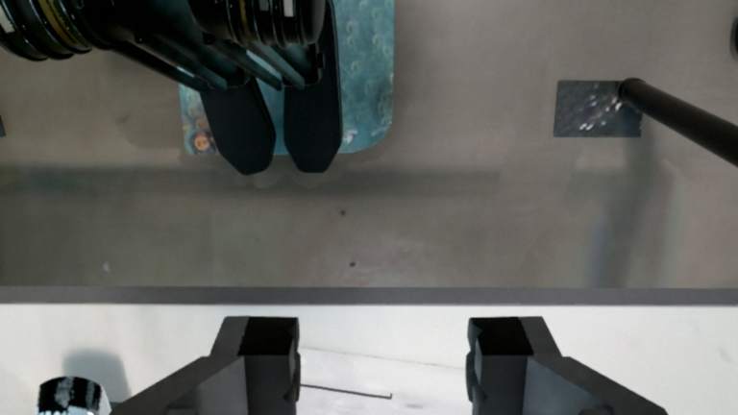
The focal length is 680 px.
How much more must the gripper move forward for its fingers to be level with the spot at 57,13 in millimeters? Answer in a sentence.
Answer: I'd say 385 mm.
The spot at 24,404 right of the gripper?
Answer: Nope
Is the spot at 57,13 positioned to the left or right of the gripper in this frame? Tell me briefly.
Answer: Left for the spot at 57,13.
distance left right from fingers to the spot at 606,289 in millimeters? Tell me briefly.
Answer: Should be 146 mm to the right.
In the gripper frame, how far must I translate up or down so I'm aligned with the spot at 24,404 in millimeters? Tell me briefly.
Answer: 190 mm down in the wrist view.
Robot, how far up or down in your own frame do you need to shift to line up with the spot at 57,13 in millimeters? Answer in a sentence.
Answer: The spot at 57,13 is 37 mm up.
